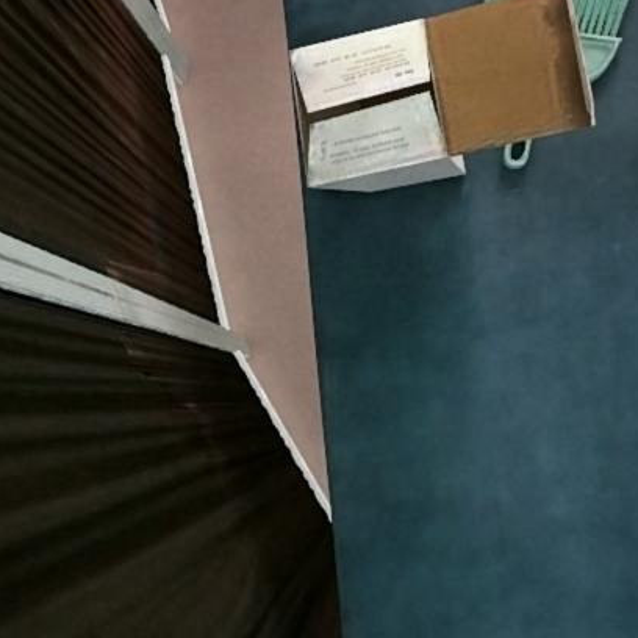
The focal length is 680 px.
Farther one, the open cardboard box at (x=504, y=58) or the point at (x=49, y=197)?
The point at (x=49, y=197).
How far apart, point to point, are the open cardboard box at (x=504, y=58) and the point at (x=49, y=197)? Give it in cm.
44.9 cm.
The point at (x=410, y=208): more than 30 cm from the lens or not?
Yes.
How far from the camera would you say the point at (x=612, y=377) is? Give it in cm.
59.6 cm.
